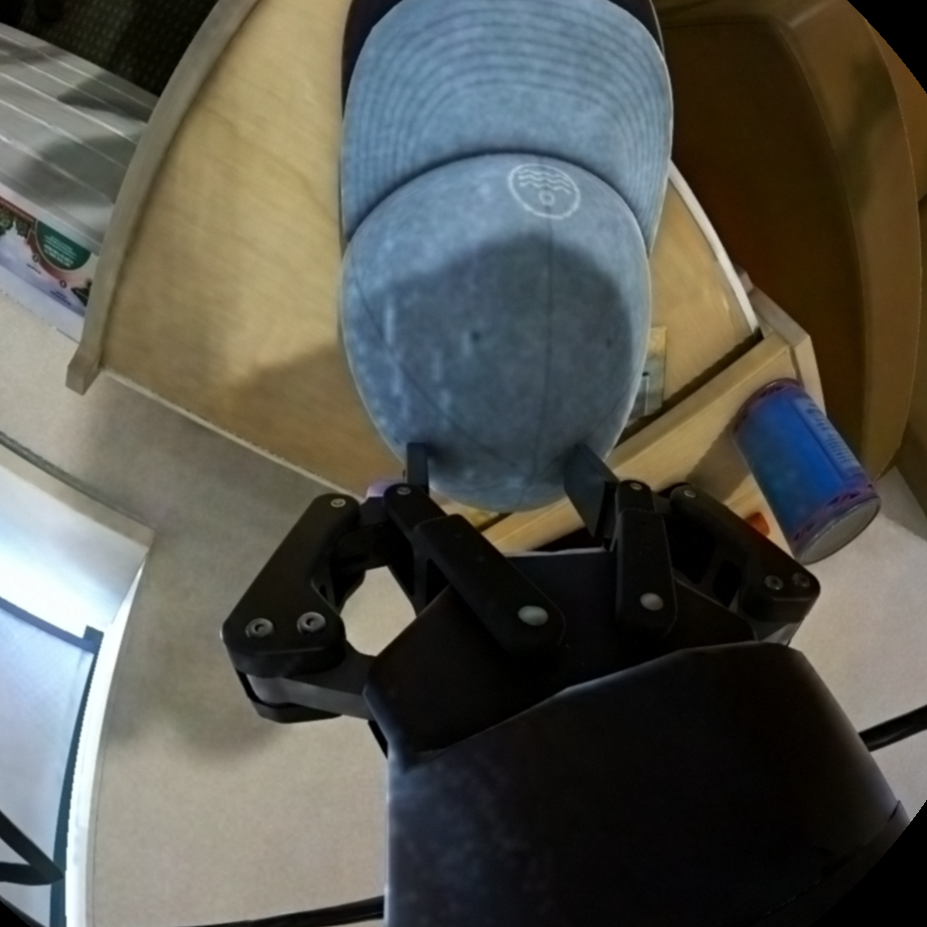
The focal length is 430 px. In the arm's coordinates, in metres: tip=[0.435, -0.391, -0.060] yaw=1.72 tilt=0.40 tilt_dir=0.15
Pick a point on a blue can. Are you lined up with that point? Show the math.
Blue can: pixel (769, 439)
Where the gripper would land: (487, 408)
Error right in the image ≈ 0.205 m
Error up in the image ≈ -0.028 m
Image right, in the arm's axes = (cos(yaw), sin(yaw)) = (cos(1.72), sin(1.72)) = (-0.149, 0.989)
Image up, in the arm's axes = (-sin(yaw), cos(yaw)) = (-0.989, -0.149)
Move = error right * image right + error up * image up = 0.205 * (-0.149, 0.989) + (-0.028) * (-0.989, -0.149) = (-0.003, 0.207) m
Goal = tip + move = (0.435, -0.391) + (-0.003, 0.207) = (0.432, -0.184) m
Distance to move = sqrt((-0.003)^2 + 0.207^2) = 0.207 m
Lined up (within 0.02 m)? 0.207 >= 0.02, so no
